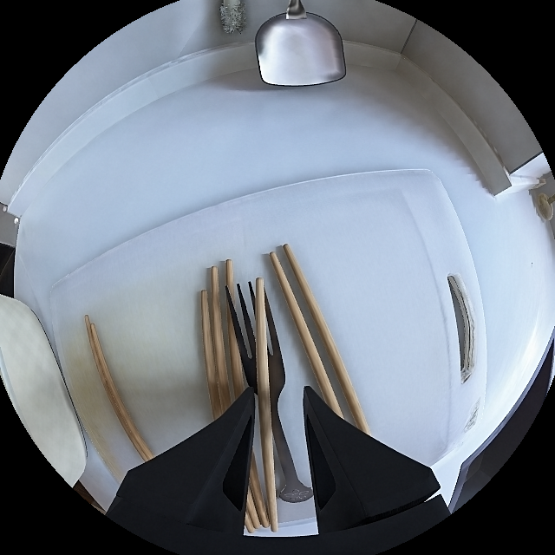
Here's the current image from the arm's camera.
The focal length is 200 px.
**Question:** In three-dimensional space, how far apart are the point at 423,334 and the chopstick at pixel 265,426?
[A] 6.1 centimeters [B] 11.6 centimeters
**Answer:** B

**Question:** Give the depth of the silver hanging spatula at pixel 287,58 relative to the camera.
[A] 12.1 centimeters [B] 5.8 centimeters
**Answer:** A

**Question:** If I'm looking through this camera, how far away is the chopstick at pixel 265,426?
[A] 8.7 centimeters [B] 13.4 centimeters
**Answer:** A

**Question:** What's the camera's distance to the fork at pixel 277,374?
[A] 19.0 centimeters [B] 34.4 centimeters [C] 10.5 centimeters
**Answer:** C

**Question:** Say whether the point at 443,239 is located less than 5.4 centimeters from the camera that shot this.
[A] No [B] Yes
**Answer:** A

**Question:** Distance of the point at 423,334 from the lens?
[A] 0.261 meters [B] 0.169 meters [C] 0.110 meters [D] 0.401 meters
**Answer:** C

